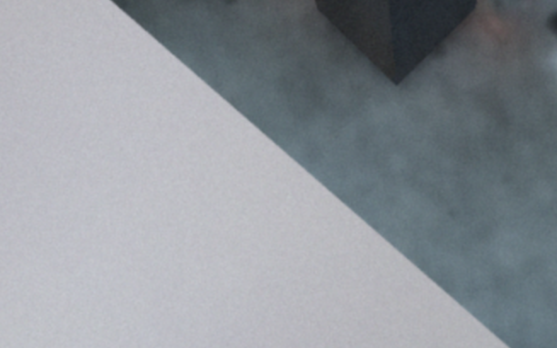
### Please report the distance between the lens and the spot at pixel <516, 231>.
Somewhere near 94.9 centimetres.

### Of the spot at pixel <285, 110> and the spot at pixel <109, 128>, which is a longer way from the camera?
The spot at pixel <285, 110> is further.

### What's the depth of the spot at pixel <385, 21> in this frame?
About 79.0 centimetres.

### Please report the distance between the lens and the spot at pixel <540, 164>.
I'd estimate 95.8 centimetres.

### Where along the depth axis is the spot at pixel <488, 125>, counting from the camera?
Maybe 97.6 centimetres.

